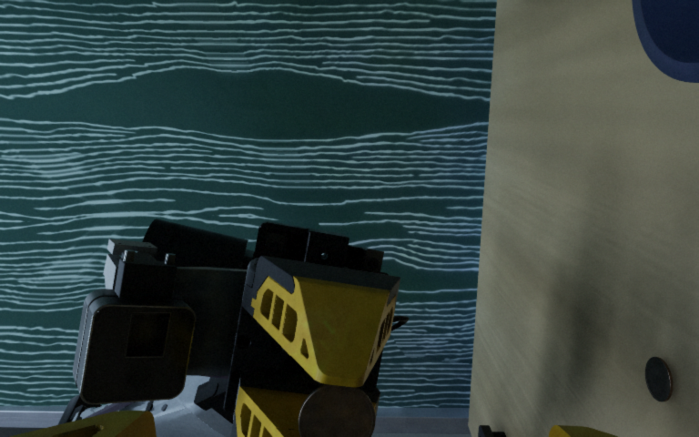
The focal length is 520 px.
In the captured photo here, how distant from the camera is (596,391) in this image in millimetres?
367

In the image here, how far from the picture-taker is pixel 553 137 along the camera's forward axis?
451 mm

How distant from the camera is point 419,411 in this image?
0.83m

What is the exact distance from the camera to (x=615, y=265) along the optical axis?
34.2cm

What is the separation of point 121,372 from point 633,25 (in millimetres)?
347

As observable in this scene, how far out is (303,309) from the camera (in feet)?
0.56

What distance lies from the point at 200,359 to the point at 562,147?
1.098ft

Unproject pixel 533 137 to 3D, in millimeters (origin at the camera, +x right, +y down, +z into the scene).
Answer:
(179, -79, 501)

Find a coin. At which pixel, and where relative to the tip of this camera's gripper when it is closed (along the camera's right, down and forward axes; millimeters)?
(661, 371), offset (173, 46, 196)

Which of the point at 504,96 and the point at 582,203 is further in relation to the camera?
the point at 504,96

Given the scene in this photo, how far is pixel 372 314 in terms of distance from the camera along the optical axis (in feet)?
0.58

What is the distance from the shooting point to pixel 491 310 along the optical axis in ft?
2.12

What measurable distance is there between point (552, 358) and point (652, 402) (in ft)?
0.49

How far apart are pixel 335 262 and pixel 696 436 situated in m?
0.20

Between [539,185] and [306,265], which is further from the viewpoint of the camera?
[539,185]

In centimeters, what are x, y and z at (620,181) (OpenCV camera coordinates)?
(17.7, -2.4, 33.7)

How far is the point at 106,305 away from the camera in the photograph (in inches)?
7.92

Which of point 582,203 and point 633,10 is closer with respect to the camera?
point 633,10
